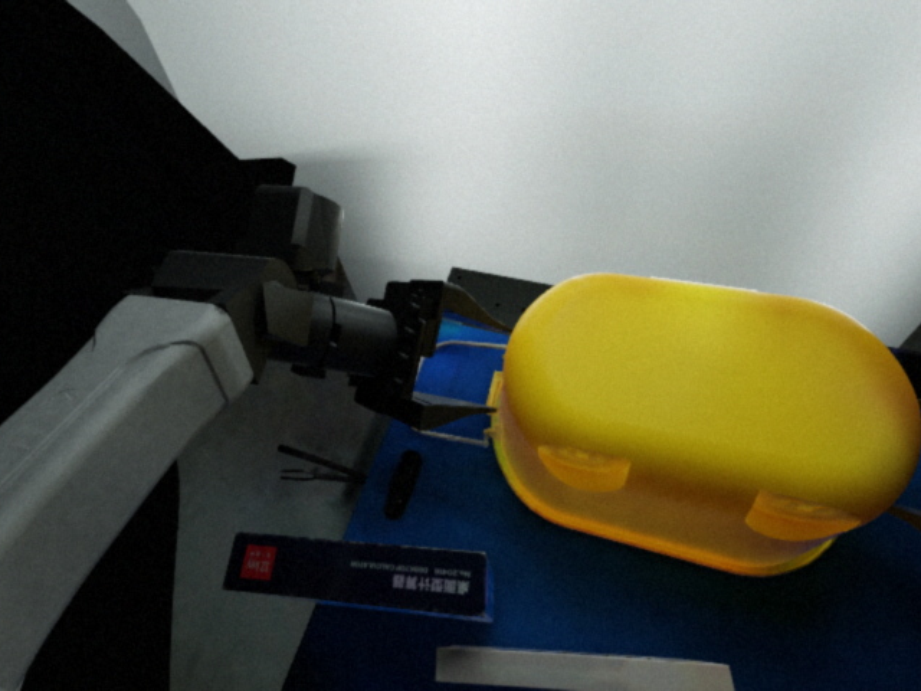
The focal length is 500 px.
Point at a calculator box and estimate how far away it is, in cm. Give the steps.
Pixel: (261, 556)
Endpoints: (229, 558), (493, 587)
Apparent span = sqrt((493 - 229)^2 + (587 - 558)^2) = 266 px
Actual span: about 17.8 cm
Depth = focal length * actual span / apparent span = 500 * 17.8 / 266 = 33.5 cm
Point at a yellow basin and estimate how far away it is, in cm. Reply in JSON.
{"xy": [613, 451], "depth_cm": 33.5}
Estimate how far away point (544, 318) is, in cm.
39.0
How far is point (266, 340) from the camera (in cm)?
29.2
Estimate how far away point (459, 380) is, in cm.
52.9
